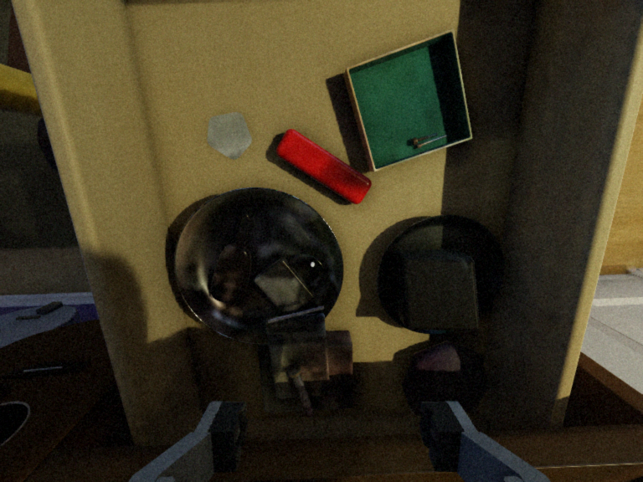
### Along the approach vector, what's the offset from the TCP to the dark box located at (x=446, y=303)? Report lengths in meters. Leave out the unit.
0.087

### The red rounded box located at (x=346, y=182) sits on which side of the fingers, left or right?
right

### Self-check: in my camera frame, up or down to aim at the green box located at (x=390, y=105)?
up

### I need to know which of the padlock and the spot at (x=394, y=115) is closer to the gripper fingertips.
padlock

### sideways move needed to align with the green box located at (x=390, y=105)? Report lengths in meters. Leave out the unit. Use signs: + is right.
+0.045

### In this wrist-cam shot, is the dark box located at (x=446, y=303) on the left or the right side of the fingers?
right

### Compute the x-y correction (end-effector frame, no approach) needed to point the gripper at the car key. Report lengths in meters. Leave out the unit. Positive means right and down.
[-0.071, -0.040]

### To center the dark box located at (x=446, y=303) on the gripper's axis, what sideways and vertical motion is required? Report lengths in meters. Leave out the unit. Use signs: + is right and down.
[+0.087, -0.014]

